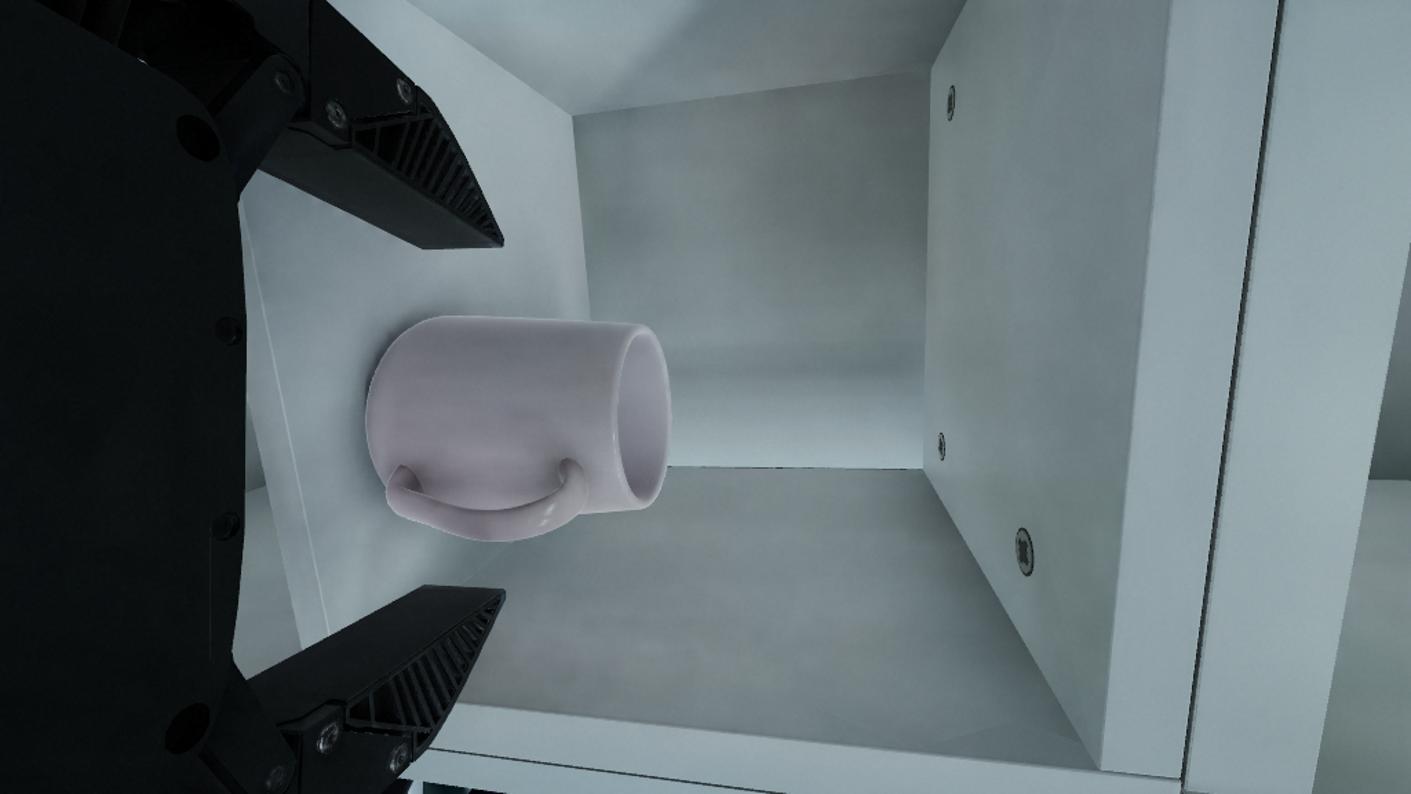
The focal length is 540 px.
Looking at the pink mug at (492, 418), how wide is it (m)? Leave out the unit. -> 0.118
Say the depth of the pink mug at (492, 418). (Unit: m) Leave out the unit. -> 0.184
